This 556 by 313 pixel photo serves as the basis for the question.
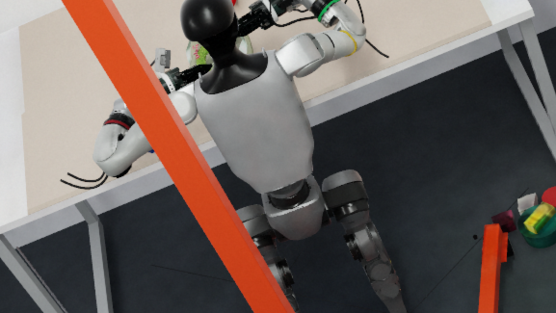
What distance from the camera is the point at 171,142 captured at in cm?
210.7

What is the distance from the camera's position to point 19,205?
340.7 centimetres

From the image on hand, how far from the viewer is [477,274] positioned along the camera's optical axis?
3.76 meters

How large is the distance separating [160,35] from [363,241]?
753 millimetres

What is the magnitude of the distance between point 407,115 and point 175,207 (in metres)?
0.76

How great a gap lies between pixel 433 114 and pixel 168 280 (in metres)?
0.93

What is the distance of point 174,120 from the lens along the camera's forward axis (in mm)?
2089

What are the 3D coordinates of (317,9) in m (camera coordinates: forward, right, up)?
(3.146, 0.088, 0.327)

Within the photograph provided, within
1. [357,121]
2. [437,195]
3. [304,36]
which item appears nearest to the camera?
[304,36]

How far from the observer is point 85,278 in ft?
14.10

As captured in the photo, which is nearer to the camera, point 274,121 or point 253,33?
point 274,121

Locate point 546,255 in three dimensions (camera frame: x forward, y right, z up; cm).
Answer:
(371.8, 70.5, -26.0)

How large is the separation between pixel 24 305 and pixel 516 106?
1.59 m

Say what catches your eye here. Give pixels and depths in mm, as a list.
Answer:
- green tub (545, 226): 3719 mm

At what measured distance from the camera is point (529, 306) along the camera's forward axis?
11.896ft

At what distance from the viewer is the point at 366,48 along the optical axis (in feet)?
10.94

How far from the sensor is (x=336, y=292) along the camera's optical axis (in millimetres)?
3896
